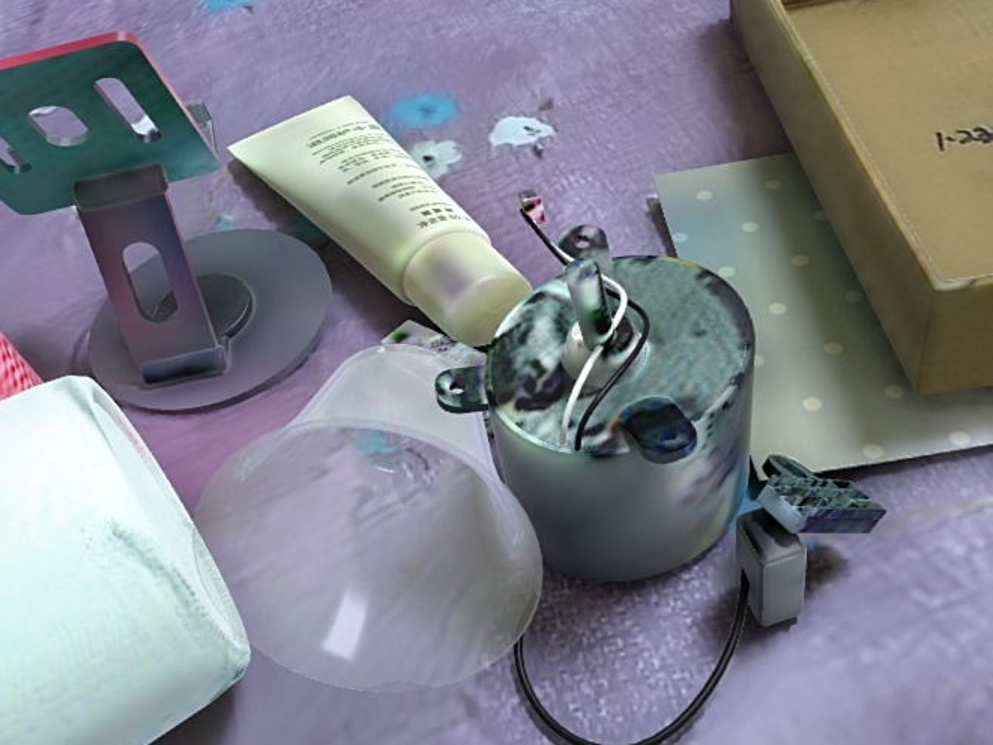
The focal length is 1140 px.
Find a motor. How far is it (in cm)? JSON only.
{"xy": [619, 440], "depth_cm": 24.0}
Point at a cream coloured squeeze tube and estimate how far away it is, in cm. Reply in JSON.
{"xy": [329, 140], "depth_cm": 40.4}
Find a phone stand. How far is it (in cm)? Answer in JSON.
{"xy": [238, 313], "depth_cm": 36.3}
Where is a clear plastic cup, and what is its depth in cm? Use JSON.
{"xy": [323, 541], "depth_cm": 28.8}
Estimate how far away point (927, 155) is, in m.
0.346
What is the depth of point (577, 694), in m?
0.259
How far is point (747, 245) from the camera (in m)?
0.341
